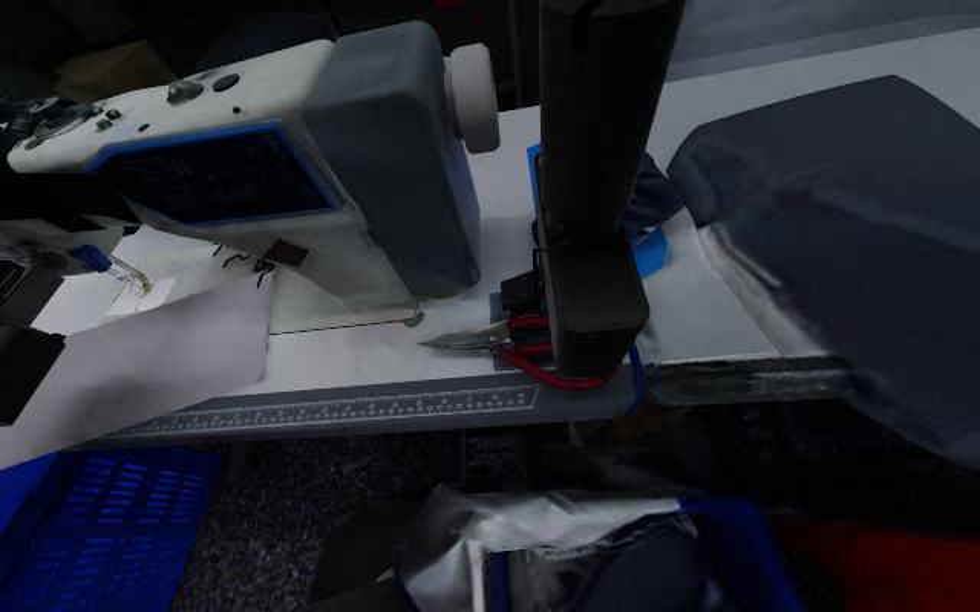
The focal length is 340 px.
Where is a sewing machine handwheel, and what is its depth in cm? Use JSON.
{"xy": [469, 110], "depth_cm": 24.3}
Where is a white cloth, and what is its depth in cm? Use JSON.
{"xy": [444, 572], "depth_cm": 55.0}
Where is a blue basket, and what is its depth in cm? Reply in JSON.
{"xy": [746, 556], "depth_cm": 55.8}
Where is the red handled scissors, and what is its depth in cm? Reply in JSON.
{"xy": [493, 343], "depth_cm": 33.3}
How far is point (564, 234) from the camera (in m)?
0.188
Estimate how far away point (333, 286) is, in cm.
36.6
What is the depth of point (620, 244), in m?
0.189
